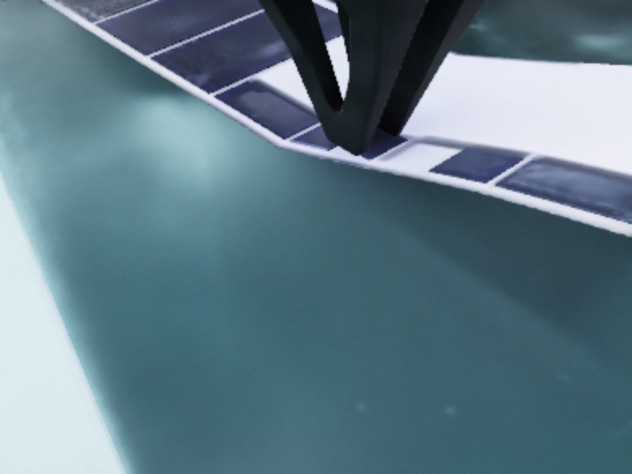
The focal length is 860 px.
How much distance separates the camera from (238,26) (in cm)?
35.9

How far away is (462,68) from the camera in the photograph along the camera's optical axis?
0.319 meters

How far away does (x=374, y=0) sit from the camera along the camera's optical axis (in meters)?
0.198

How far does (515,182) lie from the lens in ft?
0.735

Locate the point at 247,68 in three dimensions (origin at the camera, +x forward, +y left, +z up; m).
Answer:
(0.330, 0.027, 0.065)

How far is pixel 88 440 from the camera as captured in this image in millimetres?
196

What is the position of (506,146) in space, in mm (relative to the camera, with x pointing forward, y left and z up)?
(246, -54, 26)

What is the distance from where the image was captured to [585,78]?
11.07 inches

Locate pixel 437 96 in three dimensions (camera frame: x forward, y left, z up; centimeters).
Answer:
(29.9, -4.2, 4.9)

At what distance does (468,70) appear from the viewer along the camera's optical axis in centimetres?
31.6

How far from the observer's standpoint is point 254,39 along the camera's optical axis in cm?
35.0

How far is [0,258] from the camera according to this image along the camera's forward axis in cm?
24.5
